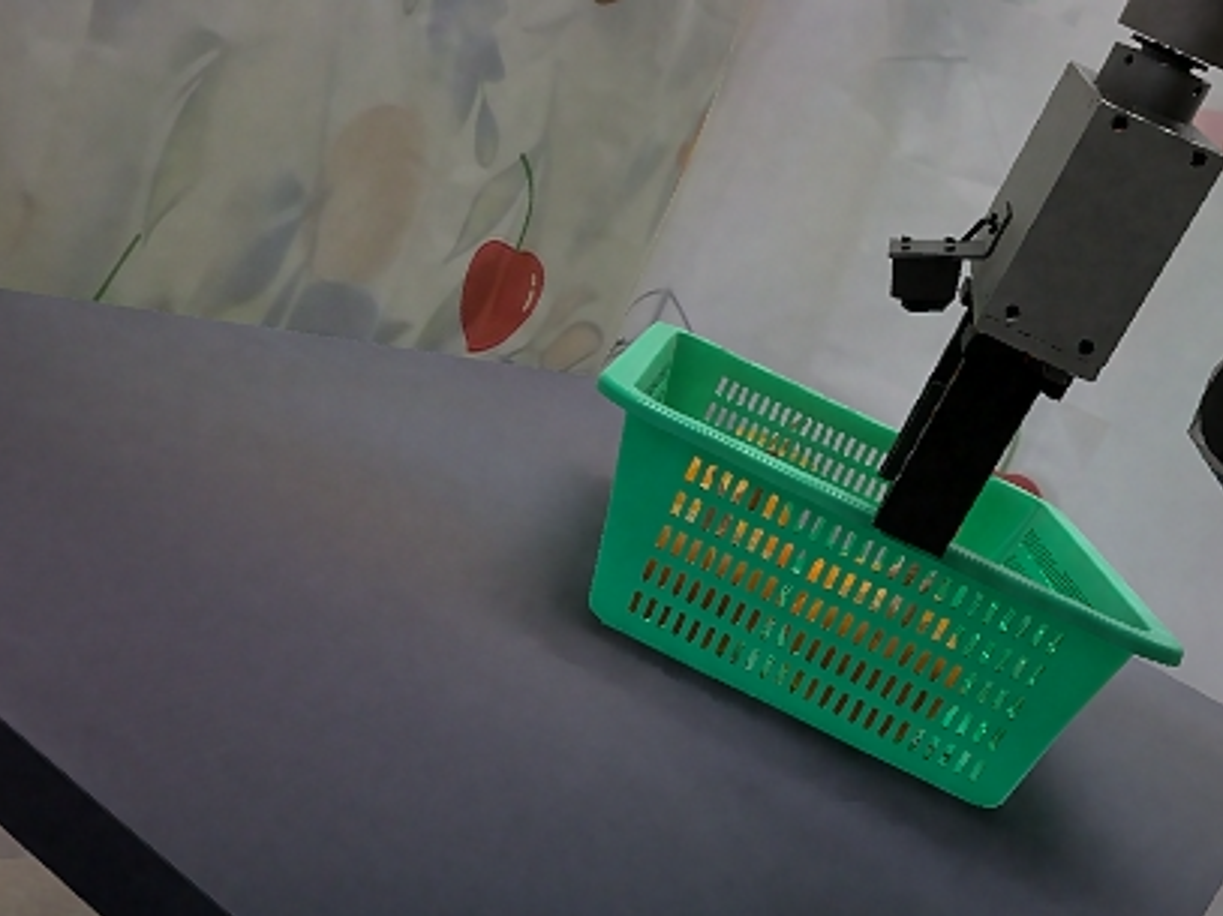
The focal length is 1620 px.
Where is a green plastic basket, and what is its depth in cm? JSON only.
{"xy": [1035, 572], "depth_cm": 86.3}
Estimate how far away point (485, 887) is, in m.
0.440
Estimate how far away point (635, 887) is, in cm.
48.0
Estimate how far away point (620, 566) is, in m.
0.694
